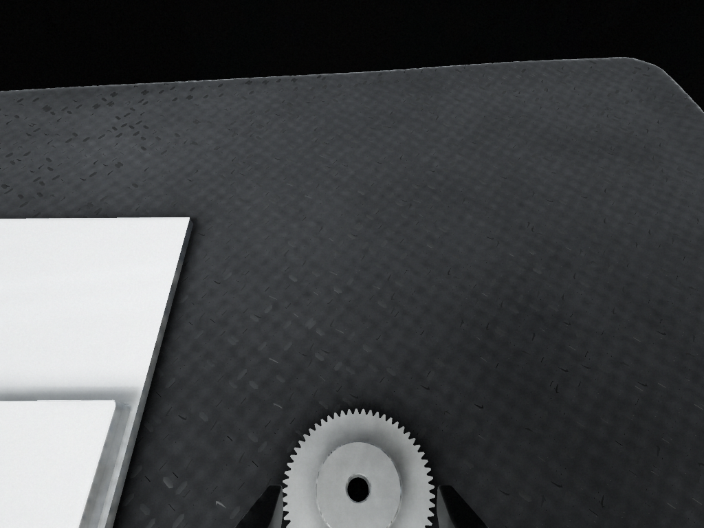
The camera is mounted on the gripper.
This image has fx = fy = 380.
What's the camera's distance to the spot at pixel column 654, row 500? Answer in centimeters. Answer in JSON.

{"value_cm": 16.5}

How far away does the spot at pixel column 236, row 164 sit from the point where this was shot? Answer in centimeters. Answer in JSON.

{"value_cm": 27.0}

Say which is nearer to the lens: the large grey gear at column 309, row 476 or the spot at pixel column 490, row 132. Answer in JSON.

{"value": "large grey gear at column 309, row 476"}

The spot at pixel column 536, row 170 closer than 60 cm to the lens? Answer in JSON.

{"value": true}

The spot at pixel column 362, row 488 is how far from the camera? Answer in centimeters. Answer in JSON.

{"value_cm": 16.8}

